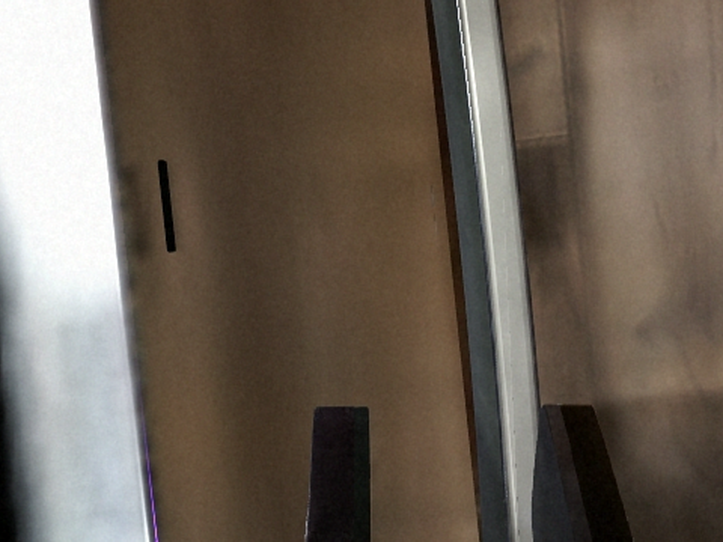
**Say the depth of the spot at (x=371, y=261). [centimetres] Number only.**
38.7

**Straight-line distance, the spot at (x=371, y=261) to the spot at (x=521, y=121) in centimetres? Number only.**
59.9

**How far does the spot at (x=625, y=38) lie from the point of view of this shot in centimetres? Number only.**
91.7

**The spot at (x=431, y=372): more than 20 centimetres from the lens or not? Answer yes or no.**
yes

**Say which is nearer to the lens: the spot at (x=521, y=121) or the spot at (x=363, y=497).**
spot at (x=363, y=497)

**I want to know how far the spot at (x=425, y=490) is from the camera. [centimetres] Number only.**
49.7

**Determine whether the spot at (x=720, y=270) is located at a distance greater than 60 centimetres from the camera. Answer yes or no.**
yes

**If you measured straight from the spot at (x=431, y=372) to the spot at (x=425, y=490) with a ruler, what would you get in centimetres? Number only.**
10.7

